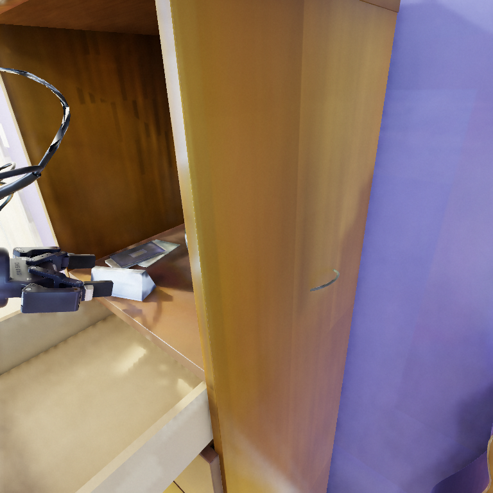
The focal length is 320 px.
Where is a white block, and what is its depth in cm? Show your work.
Pixel: (144, 285)
Edges: (122, 297), (125, 268)
Size in pixels = sqrt((125 - 122)^2 + (297 - 268)^2) = 29 px
Real size: about 4.3 cm
Depth = focal length * real size / size in pixels = 320 * 4.3 / 29 = 47.4 cm
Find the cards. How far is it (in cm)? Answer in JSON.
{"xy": [147, 251], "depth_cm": 58.3}
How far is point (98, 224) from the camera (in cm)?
56.3
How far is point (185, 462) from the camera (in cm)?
37.1
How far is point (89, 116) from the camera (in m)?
0.503
